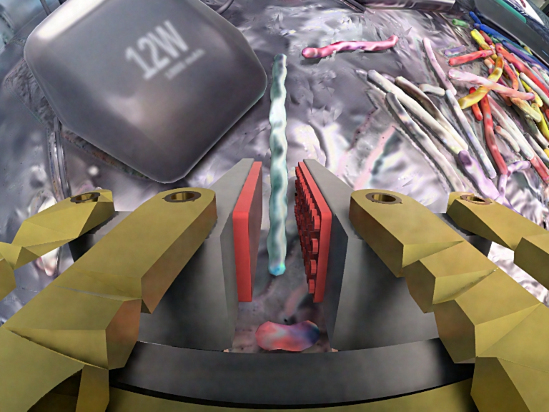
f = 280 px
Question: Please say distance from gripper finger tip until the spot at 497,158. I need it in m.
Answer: Looks like 0.131 meters.

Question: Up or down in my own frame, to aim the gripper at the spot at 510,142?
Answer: It's up in the gripper's frame.

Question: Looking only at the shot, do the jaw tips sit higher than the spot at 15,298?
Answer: Yes.

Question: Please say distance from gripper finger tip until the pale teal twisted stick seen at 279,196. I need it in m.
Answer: Looks like 0.008 meters.

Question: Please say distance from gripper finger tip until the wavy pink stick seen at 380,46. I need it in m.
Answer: Looks like 0.119 meters.

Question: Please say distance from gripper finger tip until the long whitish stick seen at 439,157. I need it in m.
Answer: Looks like 0.086 meters.

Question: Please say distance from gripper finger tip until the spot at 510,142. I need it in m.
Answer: Looks like 0.157 meters.

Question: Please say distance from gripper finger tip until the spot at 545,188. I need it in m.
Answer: Looks like 0.187 meters.

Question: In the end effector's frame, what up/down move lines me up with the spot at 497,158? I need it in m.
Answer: Go 0.015 meters up.

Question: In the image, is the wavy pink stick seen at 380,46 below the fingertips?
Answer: No.

